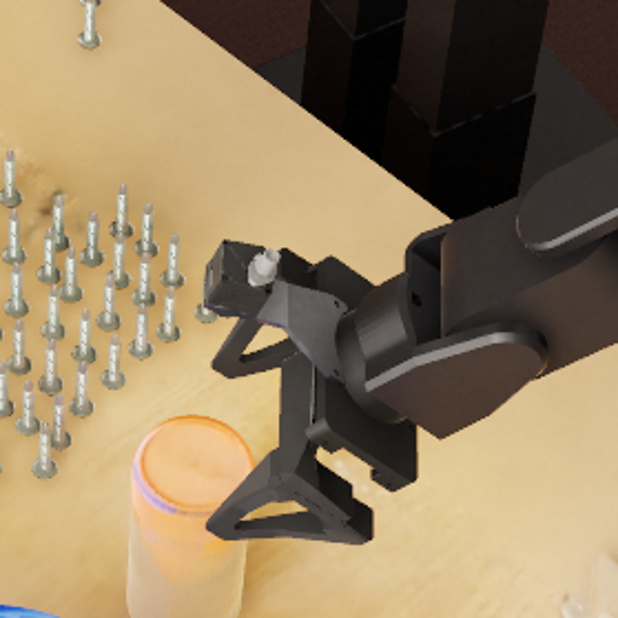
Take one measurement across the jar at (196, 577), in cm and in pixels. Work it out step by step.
True size ≈ 5.8 cm
Opposite edges: (128, 571), (243, 582)
Size in the image = √((243 - 128)² + (582 - 571)²) = 116 px
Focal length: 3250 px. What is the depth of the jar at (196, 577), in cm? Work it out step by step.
Distance from the camera = focal length · true size / size in the image = 3250 · 5.8 / 116 = 162.5 cm
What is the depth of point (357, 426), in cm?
150.3
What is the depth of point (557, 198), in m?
1.433
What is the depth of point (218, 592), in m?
1.620
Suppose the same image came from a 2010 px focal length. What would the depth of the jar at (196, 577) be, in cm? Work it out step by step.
Distance from the camera = focal length · true size / size in the image = 2010 · 5.8 / 116 = 100.5 cm
